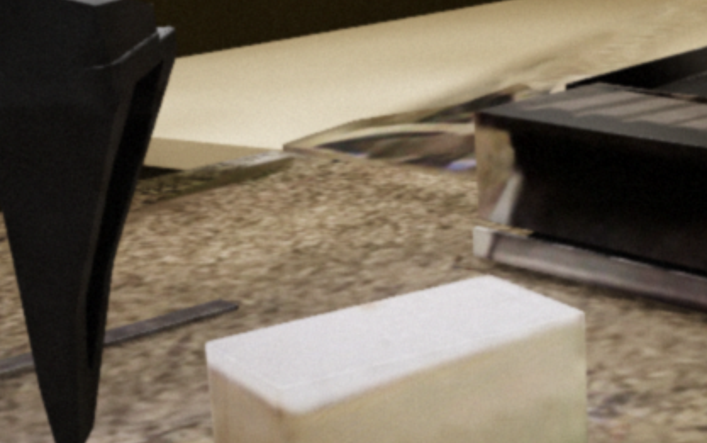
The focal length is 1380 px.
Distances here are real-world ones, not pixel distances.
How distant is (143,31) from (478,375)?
7.19 inches

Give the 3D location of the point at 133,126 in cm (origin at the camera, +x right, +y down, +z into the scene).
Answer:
(-4.1, -1.8, 26.1)

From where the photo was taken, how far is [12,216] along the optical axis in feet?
0.72

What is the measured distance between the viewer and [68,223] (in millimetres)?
220

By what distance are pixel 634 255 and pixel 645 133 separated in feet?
0.21

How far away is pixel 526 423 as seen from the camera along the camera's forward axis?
1.305ft

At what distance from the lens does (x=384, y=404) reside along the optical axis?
0.37 metres

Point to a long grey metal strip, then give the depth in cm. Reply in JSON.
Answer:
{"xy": [189, 318], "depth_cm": 60.0}

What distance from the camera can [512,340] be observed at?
39.0cm

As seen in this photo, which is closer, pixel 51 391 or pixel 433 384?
pixel 51 391

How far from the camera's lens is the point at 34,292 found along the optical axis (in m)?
0.23

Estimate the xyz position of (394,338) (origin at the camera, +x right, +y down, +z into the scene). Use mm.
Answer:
(11, 33, 389)

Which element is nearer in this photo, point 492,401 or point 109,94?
point 109,94

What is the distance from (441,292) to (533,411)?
0.169 feet

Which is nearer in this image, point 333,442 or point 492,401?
point 333,442

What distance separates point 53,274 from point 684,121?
1.497 feet

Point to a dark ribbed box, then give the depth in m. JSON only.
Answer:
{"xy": [601, 138], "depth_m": 0.615}

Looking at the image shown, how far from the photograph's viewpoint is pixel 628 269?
592 millimetres

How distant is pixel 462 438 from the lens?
1.270ft
